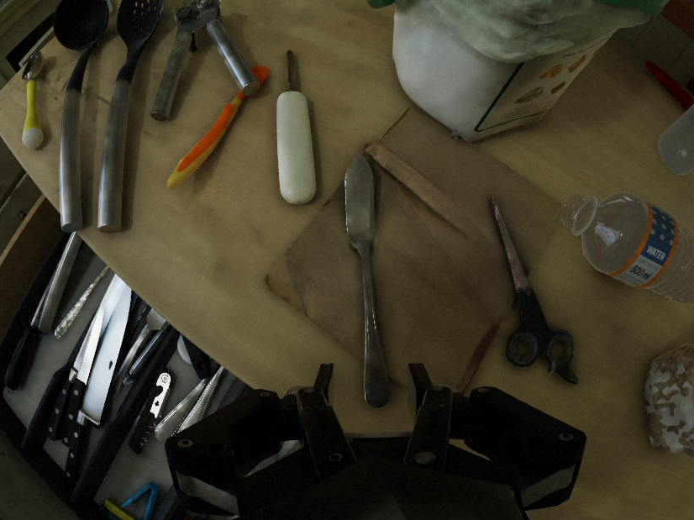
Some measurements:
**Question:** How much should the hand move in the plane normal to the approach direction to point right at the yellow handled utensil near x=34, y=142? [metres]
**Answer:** Left 0.356 m / up 0.170 m.

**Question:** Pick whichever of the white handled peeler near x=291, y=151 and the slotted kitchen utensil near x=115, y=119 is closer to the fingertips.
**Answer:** The white handled peeler.

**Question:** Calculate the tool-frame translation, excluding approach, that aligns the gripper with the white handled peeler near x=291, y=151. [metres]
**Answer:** Left 0.062 m / up 0.144 m.

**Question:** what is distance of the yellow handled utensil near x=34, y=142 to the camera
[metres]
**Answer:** 0.282 m.

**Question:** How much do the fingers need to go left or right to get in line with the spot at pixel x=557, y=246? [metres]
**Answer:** Right 0.165 m.

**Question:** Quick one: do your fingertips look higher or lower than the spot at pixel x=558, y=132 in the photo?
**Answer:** Lower.

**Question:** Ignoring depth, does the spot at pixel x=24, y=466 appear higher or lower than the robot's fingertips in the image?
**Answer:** Lower.

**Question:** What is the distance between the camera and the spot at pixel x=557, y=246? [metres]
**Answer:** 0.295 m.

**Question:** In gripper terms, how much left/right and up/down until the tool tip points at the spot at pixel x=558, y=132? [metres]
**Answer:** Right 0.202 m / up 0.183 m.

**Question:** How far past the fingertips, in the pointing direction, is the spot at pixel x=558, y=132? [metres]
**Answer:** 0.155 m.

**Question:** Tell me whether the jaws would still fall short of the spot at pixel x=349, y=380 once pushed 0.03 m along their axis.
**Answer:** Yes.

